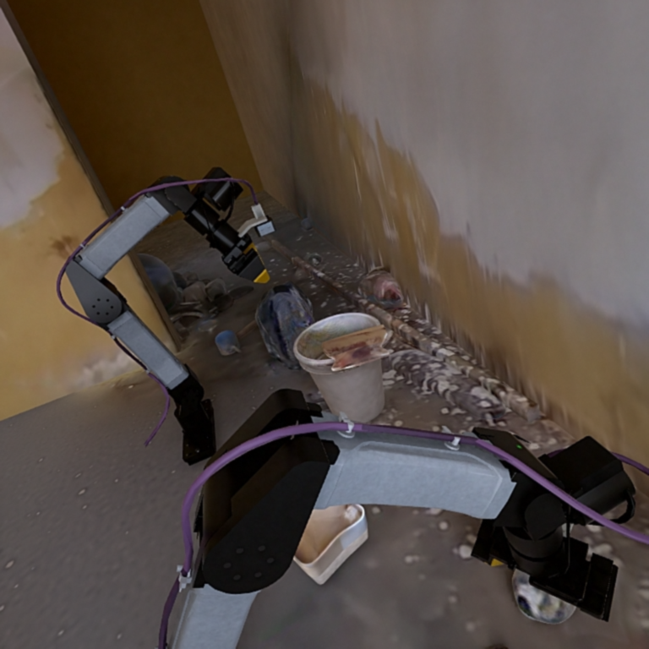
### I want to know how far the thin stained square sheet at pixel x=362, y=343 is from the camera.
80.3 centimetres.

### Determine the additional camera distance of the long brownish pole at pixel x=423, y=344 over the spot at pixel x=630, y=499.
63.5 centimetres.

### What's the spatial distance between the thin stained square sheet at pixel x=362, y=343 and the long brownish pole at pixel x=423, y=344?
29.6 centimetres.

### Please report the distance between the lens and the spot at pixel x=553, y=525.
38.9 centimetres.

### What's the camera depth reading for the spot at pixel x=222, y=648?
36.7 centimetres.

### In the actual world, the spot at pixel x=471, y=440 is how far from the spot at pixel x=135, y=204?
71.9 centimetres.

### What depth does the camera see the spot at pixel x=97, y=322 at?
81.6 centimetres.

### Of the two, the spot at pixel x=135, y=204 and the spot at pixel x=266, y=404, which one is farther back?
The spot at pixel x=135, y=204.

